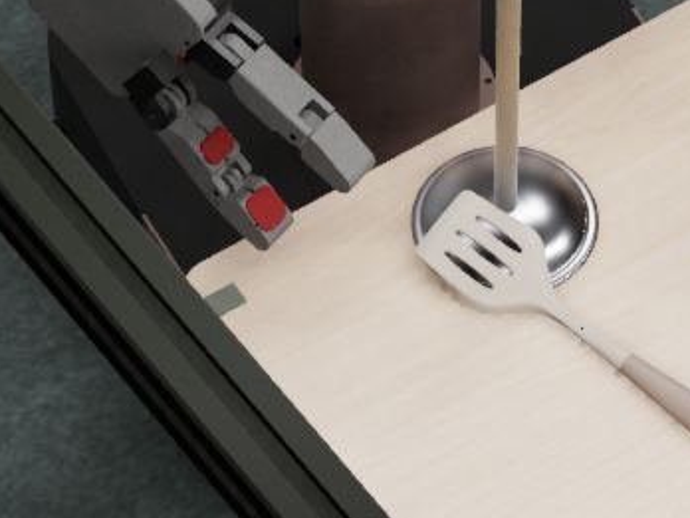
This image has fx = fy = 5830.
> Which would the camera see as farther away: point (66, 477) or point (260, 179)?
Point (66, 477)
> What is the distance between the camera and the slotted spatula at (530, 262), in metres?
4.51 m
> Point (583, 409) is how far from the camera, in metres?
4.46 m
